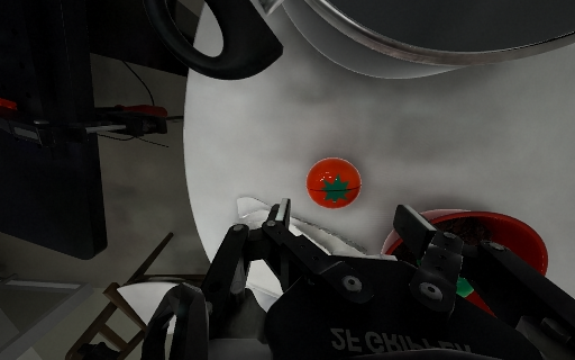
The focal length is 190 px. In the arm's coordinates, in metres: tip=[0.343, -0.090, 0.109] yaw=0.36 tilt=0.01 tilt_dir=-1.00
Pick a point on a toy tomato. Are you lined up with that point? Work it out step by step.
Toy tomato: at (326, 174)
Spot straight below the gripper: (334, 189)
Offset right in the picture: about -0.009 m
Offset up in the picture: about 0.015 m
Picture right, in the arm's axes = (cos(yaw), sin(yaw)) = (cos(0.36), sin(0.36)) = (0.936, 0.352)
Picture up, in the arm's axes = (-sin(yaw), cos(yaw)) = (-0.352, 0.936)
Move = offset right * picture right + offset up * picture up = -0.009 * (0.936, 0.352) + 0.015 * (-0.352, 0.936) = (-0.014, 0.011) m
Goal = tip + move = (0.343, -0.090) + (-0.014, 0.011) = (0.329, -0.079) m
Distance to move = sqrt((-0.014)^2 + 0.011^2) = 0.018 m
Lined up (within 0.02 m)? 0.018 < 0.02, so yes
